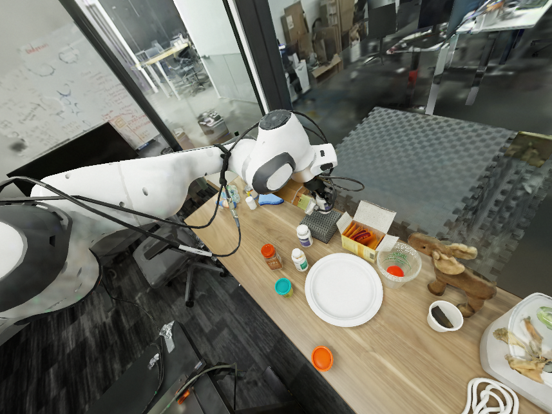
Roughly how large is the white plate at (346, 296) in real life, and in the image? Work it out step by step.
True size ≈ 21.8 cm
Edge pixels: (304, 289), (382, 289)
Size in the image = 382 − 304 = 78 px
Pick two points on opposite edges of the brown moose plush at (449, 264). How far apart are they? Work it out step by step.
True size ≈ 19.2 cm
Edge pixels: (433, 236), (477, 312)
Size in the image = √((477 − 433)² + (312 − 236)²) = 88 px
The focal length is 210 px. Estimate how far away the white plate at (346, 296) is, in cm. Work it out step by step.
Depth = focal length × true size ÷ size in the image = 210 × 21.8 ÷ 78 = 58.7 cm
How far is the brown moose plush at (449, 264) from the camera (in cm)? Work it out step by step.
Depth = focal length × true size ÷ size in the image = 210 × 19.2 ÷ 88 = 45.8 cm
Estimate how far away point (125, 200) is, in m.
0.309
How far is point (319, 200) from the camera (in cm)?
68.2
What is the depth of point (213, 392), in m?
0.523
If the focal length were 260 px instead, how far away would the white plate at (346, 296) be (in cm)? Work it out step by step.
Depth = focal length × true size ÷ size in the image = 260 × 21.8 ÷ 78 = 72.7 cm
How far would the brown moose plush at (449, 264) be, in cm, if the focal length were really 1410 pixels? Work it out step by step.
Depth = focal length × true size ÷ size in the image = 1410 × 19.2 ÷ 88 = 307.6 cm
